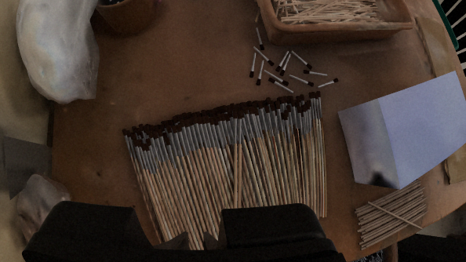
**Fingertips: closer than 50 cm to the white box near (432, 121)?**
Yes

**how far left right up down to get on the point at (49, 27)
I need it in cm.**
16.9 cm to the left / 12.5 cm up

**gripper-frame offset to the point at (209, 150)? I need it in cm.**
1.4 cm to the right / 3.2 cm down / 16.1 cm forward

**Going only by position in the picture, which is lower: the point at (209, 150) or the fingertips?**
The fingertips

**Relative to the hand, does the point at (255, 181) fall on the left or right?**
Right

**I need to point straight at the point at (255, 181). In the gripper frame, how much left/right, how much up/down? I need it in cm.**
6.8 cm to the right / 5.9 cm down

